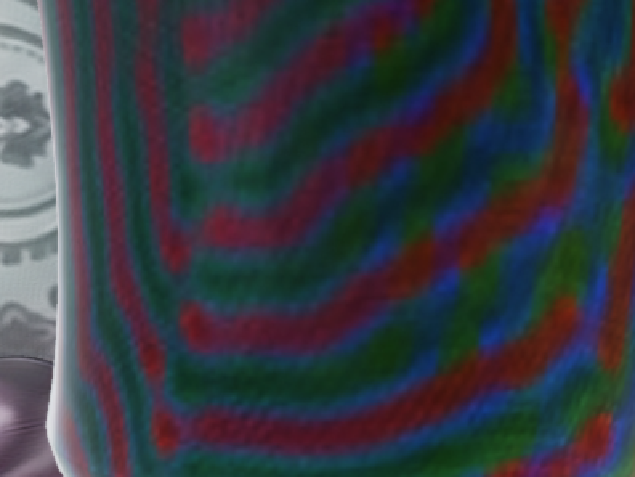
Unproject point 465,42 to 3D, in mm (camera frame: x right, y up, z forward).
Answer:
(25, 33, 135)

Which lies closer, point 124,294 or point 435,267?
point 435,267

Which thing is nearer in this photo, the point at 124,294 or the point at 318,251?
the point at 318,251

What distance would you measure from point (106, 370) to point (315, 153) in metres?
0.07

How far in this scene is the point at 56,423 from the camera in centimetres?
19.5

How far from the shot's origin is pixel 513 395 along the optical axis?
5.82 inches

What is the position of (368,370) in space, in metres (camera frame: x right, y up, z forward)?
(0.009, -0.023, 0.145)

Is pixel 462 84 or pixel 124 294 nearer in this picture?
pixel 462 84

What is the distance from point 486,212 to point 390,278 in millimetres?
20

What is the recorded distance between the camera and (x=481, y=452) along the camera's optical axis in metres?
0.15

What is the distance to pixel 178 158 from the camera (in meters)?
0.15

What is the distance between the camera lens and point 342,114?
13.8cm

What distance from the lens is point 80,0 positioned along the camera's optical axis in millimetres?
160

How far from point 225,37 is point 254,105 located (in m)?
0.01

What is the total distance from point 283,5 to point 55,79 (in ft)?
0.20

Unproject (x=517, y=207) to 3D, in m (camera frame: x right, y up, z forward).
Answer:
(0.035, 0.005, 0.141)

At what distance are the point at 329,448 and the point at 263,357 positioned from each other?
2.1 cm

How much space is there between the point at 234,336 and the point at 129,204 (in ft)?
0.11

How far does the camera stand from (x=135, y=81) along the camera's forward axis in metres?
0.15

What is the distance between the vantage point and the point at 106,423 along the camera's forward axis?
17.1 cm

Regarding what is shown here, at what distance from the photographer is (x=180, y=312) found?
6.07 inches
